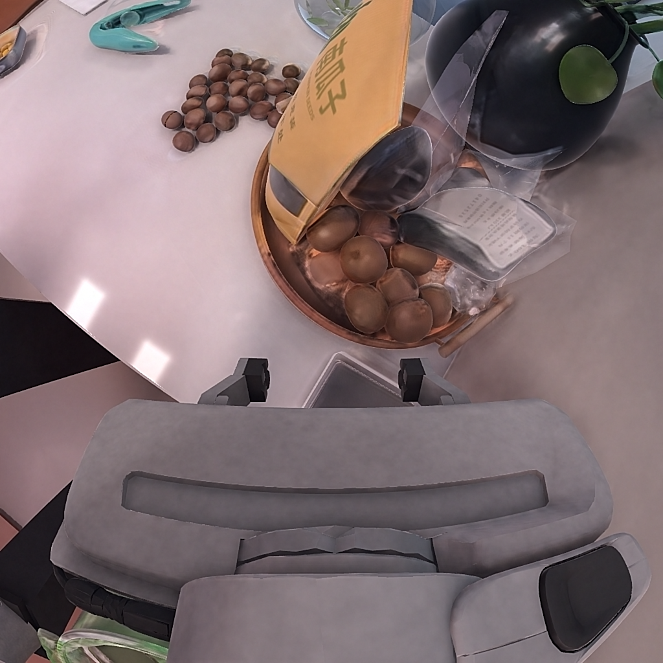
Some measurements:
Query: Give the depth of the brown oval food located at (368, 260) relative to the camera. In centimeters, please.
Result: 28.2 centimeters.
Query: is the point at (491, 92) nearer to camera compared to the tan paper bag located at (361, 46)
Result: No.
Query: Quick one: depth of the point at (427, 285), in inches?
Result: 12.6 inches.
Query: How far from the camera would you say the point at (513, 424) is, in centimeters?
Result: 11.1 centimeters.
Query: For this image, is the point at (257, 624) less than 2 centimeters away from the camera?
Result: No.
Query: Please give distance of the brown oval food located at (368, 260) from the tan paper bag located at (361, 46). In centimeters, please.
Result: 18.3 centimeters.
